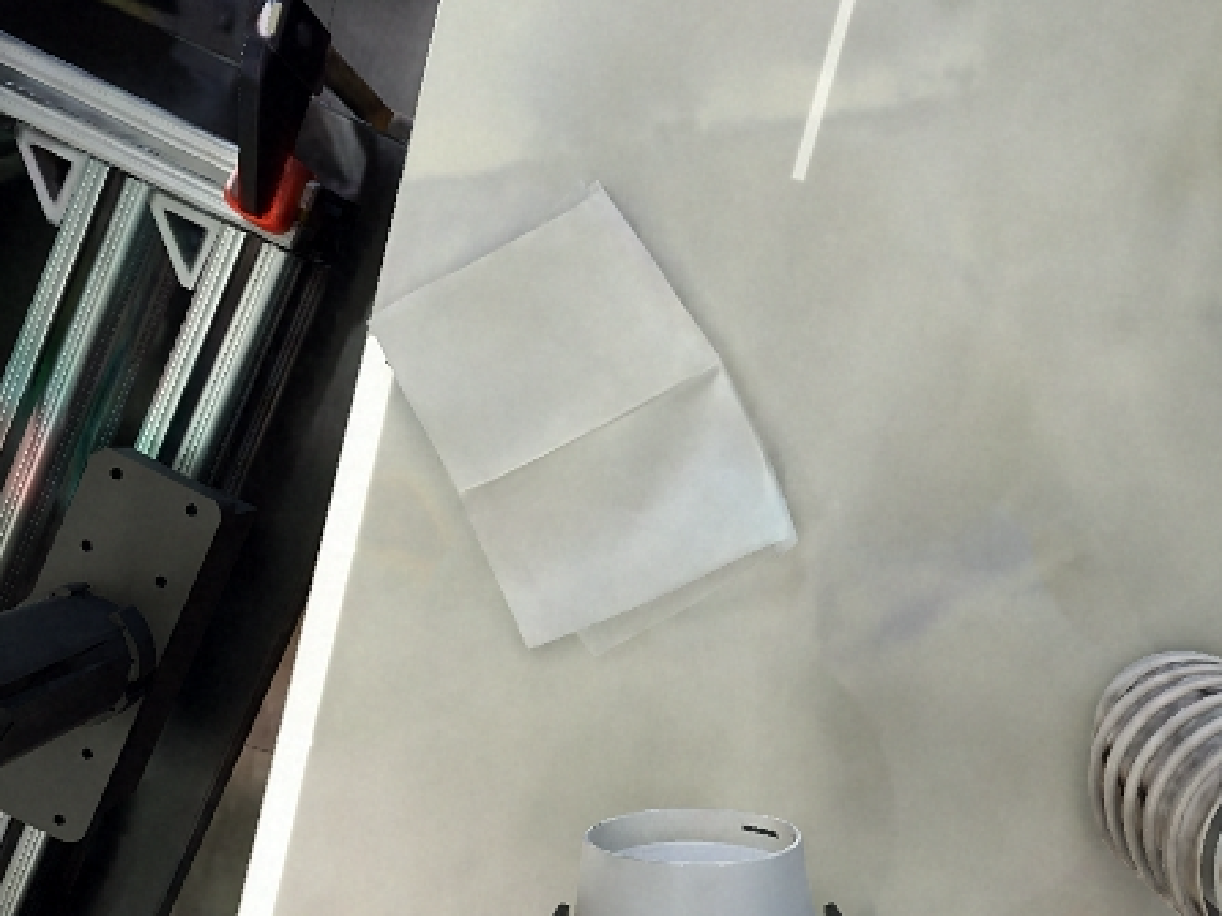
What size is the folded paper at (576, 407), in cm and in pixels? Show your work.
Physical span ≈ 16.5 cm
Edges: (497, 249), (679, 611)
Span in the image = √((679 - 497)² + (611 - 249)²) = 405 px
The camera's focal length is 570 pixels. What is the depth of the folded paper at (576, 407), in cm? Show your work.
Depth = focal length · physical span / span in the image = 570 · 16.5 / 405 = 23.2 cm
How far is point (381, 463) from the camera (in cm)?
24.0
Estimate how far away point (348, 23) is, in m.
1.05
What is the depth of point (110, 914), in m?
0.36
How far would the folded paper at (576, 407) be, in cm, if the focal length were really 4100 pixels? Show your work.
Depth = focal length · physical span / span in the image = 4100 · 16.5 / 405 = 167.0 cm
